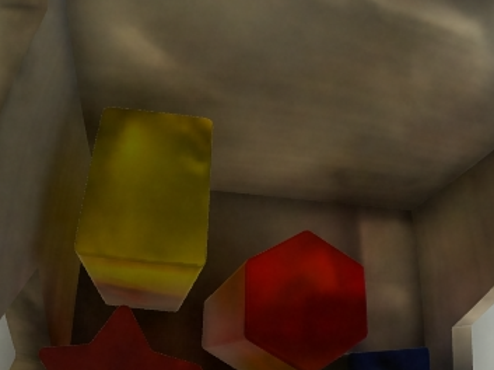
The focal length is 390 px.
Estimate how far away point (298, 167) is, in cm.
11.3
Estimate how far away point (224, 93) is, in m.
0.09
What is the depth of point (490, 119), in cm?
8.5
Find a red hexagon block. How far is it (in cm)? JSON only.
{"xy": [297, 303], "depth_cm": 6.6}
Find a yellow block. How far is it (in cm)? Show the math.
Position in the image: (149, 187)
Edge pixels: (82, 202), (208, 217)
Apparent size = sqrt((208 - 82)^2 + (217 - 202)^2) = 127 px
Actual size: about 2.2 cm
Depth = focal length * actual size / apparent size = 390 * 2.2 / 127 = 6.8 cm
